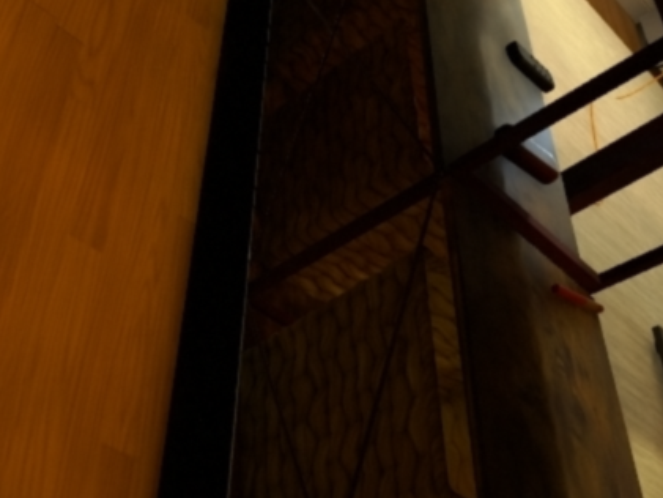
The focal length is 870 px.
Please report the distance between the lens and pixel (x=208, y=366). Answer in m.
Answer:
about 1.14 meters
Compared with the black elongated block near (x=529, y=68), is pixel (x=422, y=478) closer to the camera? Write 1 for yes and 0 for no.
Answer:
1
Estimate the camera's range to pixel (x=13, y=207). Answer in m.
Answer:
about 1.13 meters
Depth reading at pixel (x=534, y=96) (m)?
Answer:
about 1.46 meters
